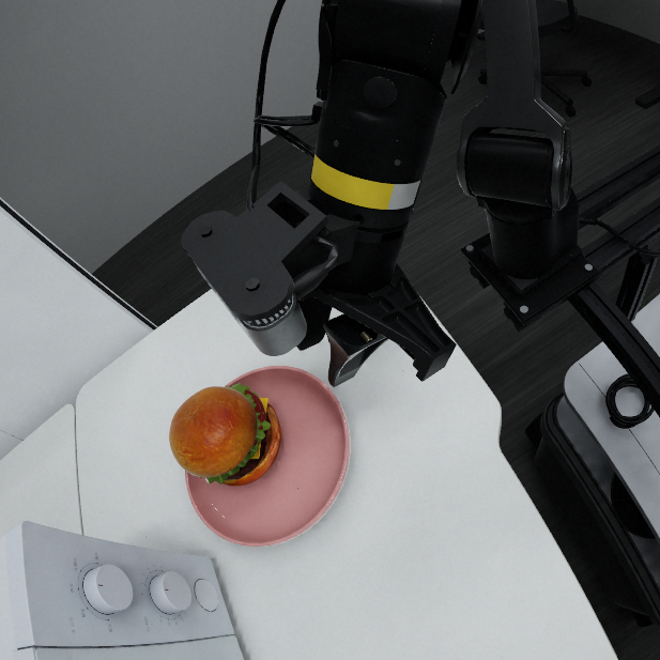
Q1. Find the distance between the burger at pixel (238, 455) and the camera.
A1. It's 38.3 cm away.

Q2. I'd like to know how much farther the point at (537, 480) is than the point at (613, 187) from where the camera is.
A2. The point at (537, 480) is 52.4 cm farther back.

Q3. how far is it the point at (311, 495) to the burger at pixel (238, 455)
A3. The distance is about 9.0 cm.

